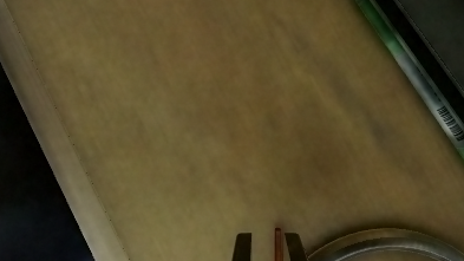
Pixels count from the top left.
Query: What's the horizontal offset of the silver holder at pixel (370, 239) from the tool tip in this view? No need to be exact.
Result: 5 centimetres to the right
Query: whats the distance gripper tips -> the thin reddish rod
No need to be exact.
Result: 2 centimetres
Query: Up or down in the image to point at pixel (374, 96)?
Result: up
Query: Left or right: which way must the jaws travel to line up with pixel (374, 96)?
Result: right
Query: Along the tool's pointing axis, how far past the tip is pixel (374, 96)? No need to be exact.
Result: 2 centimetres
